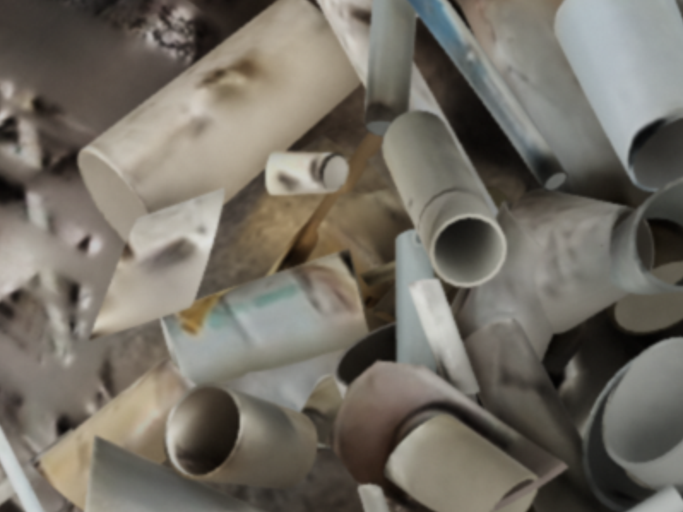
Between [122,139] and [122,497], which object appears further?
[122,139]

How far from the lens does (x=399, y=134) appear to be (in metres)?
2.905

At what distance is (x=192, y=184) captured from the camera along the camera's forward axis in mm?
2999

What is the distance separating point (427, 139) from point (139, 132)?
29.1 centimetres

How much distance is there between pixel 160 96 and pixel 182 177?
8.8 centimetres

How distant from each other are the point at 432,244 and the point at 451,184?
3.21 inches

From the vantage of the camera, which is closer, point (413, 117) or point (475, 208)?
point (475, 208)

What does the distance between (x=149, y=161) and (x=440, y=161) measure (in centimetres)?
31.1

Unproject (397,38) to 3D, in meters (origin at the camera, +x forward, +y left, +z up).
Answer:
(2.977, -0.050, 0.193)

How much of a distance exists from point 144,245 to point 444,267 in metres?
0.309

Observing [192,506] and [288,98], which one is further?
[288,98]

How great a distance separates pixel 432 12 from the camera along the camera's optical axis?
2.927 metres

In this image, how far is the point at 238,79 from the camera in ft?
9.930

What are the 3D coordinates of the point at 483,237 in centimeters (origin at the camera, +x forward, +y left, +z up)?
(276.8, -11.7, 1.5)

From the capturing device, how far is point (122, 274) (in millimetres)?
2898

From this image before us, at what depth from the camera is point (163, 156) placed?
9.811 feet

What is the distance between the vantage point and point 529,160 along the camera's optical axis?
9.179ft

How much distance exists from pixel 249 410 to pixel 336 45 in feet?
1.294

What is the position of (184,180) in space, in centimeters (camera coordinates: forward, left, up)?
(299.4, 14.2, 6.8)

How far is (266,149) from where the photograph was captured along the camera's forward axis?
119.73 inches

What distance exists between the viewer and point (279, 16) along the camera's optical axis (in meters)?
3.064
